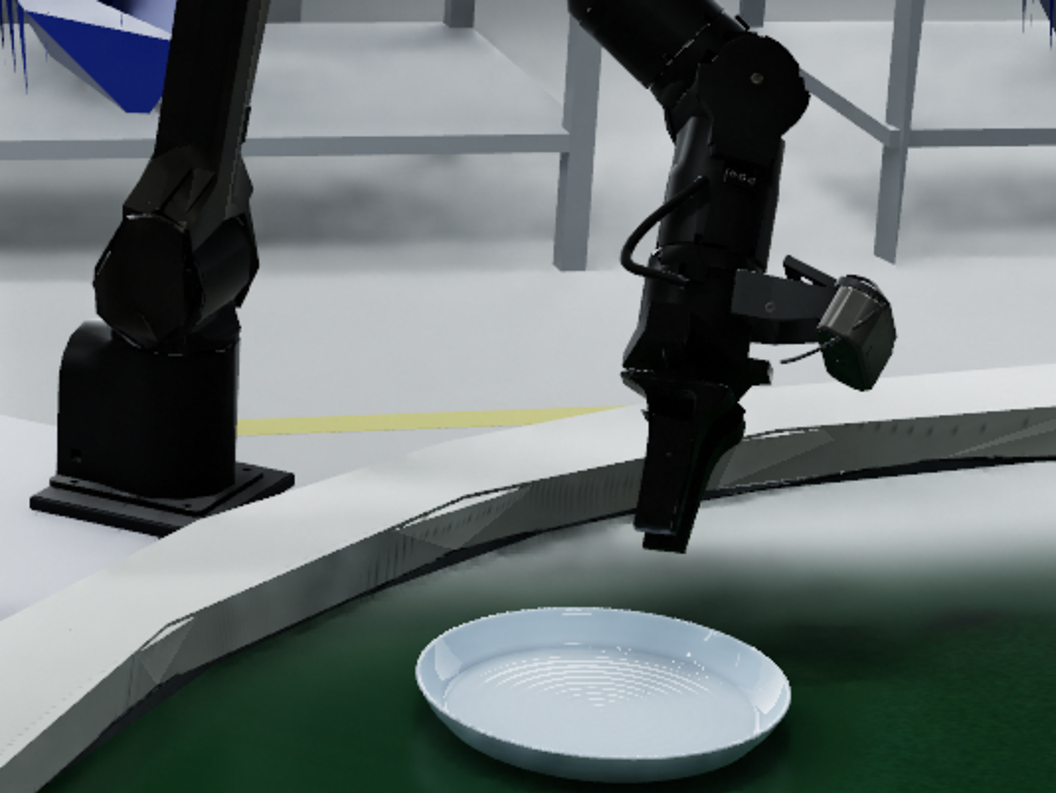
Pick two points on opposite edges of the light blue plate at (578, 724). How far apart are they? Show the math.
True span ≈ 17.8 cm
Edges: (417, 680), (788, 709)
Apparent span = √((788 − 417)² + (709 − 680)²) = 372 px
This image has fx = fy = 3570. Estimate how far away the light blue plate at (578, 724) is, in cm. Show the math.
Depth = focal length × true span ÷ apparent span = 3570 × 17.8 ÷ 372 = 170.8 cm
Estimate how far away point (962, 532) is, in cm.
198.8
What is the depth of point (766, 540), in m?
1.957
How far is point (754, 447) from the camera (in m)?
2.015
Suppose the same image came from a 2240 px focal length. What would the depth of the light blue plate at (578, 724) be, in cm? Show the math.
Depth = focal length × true span ÷ apparent span = 2240 × 17.8 ÷ 372 = 107.2 cm
